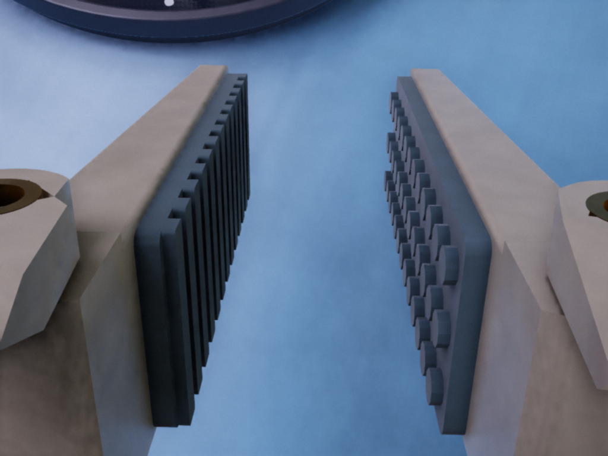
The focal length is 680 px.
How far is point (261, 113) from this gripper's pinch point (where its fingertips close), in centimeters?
4.8

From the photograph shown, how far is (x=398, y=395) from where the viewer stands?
12.8 centimetres

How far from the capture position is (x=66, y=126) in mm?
144

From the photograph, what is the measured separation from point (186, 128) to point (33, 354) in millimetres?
37

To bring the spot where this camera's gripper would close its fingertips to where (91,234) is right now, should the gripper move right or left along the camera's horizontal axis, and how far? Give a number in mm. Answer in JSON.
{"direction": "left", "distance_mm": 17}

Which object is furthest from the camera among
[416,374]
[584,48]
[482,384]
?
[584,48]

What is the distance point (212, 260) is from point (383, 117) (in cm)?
8.6

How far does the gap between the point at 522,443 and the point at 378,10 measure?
0.131 m

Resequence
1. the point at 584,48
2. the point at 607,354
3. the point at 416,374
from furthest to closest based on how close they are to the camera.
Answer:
the point at 584,48 → the point at 416,374 → the point at 607,354

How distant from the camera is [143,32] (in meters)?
0.142

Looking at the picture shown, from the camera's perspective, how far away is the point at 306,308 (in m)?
0.133

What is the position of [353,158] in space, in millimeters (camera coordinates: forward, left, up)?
(144, -10, 15)

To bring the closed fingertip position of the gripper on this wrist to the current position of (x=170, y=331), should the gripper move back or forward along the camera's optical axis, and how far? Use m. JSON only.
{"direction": "back", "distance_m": 0.046}

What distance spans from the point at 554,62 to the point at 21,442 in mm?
144

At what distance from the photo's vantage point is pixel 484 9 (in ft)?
0.521

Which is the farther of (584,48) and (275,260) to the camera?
(584,48)

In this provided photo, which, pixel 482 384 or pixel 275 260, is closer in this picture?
pixel 482 384

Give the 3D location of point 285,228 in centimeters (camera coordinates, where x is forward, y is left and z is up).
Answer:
(13.8, 0.4, 0.0)

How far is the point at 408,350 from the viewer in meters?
0.131

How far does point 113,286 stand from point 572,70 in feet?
0.448

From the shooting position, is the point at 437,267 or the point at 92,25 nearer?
the point at 437,267

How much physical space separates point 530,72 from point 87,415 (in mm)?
136

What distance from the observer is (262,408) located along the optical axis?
126 millimetres

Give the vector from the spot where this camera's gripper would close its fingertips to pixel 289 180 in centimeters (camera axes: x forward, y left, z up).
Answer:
(4.0, 0.5, -0.3)

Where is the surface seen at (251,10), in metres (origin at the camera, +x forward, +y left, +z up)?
(0.141, 0.011, 0.045)

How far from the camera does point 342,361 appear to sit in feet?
0.426

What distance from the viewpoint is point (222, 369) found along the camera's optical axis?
0.421 feet
